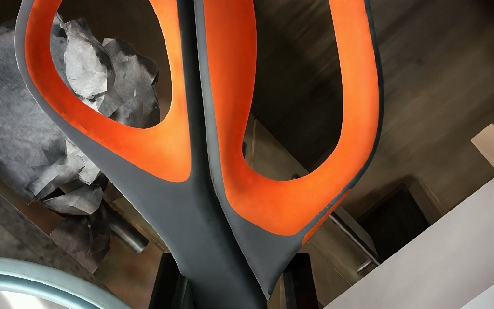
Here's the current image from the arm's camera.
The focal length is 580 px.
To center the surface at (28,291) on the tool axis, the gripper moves 0.088 metres left and 0.052 metres down.
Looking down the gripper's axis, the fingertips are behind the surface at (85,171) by 0.156 metres.
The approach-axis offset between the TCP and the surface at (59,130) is 0.170 metres.
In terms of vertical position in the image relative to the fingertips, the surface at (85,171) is further up.
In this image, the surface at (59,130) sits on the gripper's left.
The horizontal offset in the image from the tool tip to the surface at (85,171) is 0.083 metres left.
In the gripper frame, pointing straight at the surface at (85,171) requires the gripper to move down.
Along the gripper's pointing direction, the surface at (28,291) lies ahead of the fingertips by 0.079 metres.
